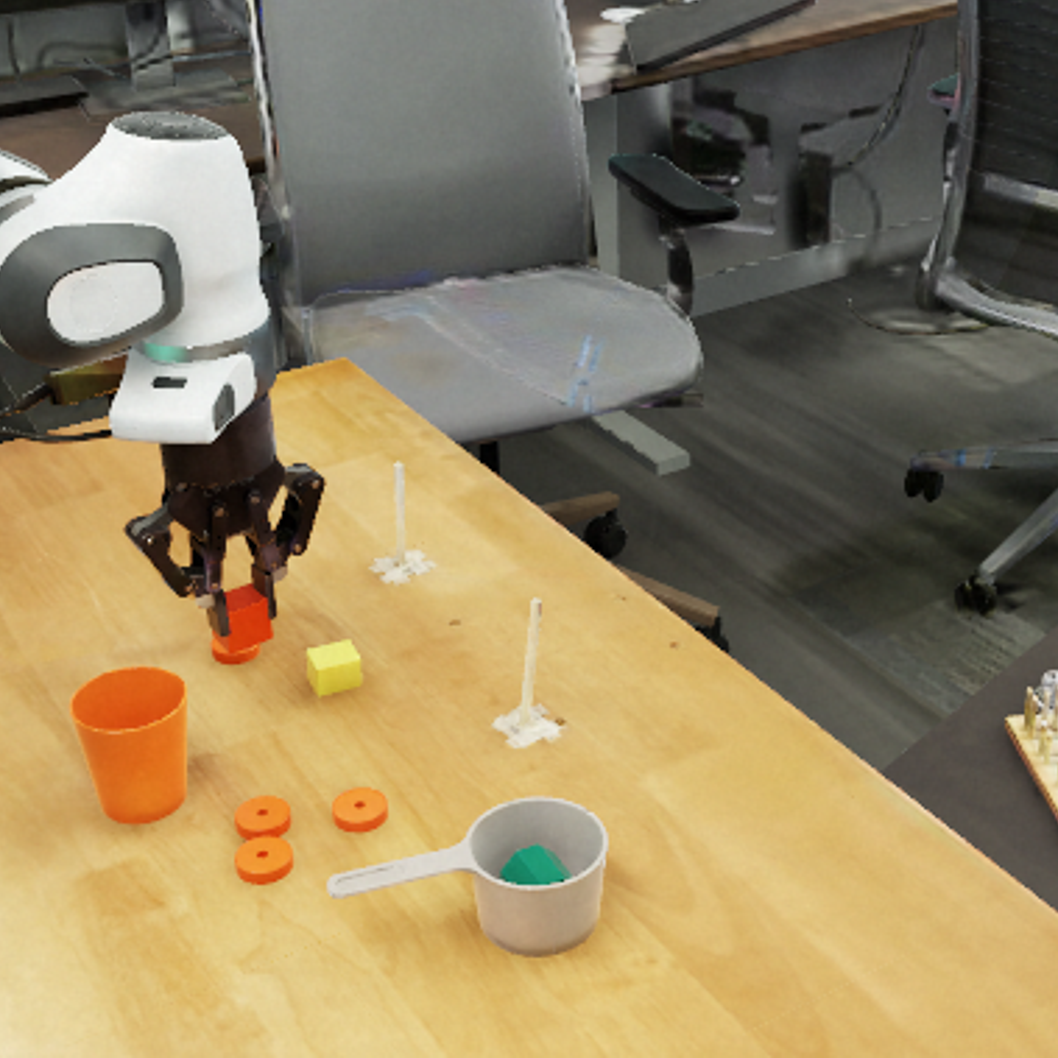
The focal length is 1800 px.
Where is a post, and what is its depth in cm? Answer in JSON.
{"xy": [520, 729], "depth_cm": 128.9}
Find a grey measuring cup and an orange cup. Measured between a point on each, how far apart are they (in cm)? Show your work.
Grey measuring cup: pixel (515, 830), depth ≈ 113.3 cm
Orange cup: pixel (143, 763), depth ≈ 117.8 cm
Gap across the image ≈ 24.7 cm
Depth gap = 117.8 - 113.3 = 4.5 cm
Straight-line distance = √(gap across the image² + depth gap²) = √(24.7² + 4.5²) = 25.1 cm
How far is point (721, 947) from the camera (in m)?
1.091
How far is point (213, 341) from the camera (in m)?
1.101
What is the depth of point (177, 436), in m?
1.078
